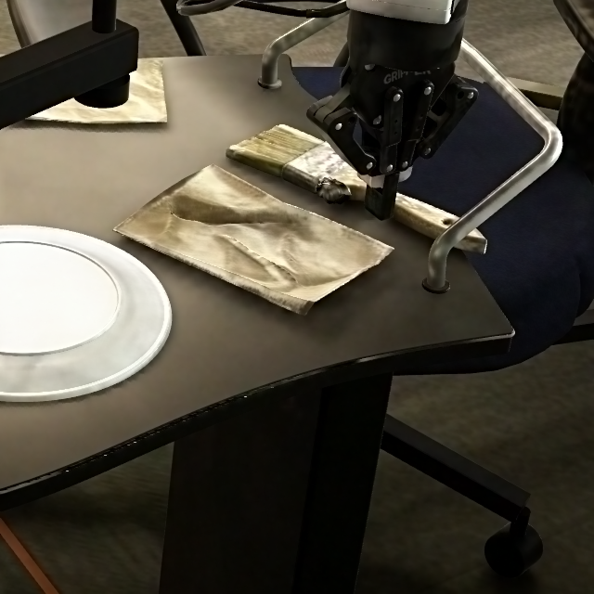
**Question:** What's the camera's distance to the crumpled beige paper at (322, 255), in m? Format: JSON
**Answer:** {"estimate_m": 1.29}

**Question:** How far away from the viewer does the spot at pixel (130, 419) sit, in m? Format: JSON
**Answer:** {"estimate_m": 1.13}

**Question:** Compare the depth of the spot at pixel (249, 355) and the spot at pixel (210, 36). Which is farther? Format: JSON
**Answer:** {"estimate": "spot at pixel (210, 36)"}

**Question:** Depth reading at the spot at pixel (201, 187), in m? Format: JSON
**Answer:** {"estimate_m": 1.34}

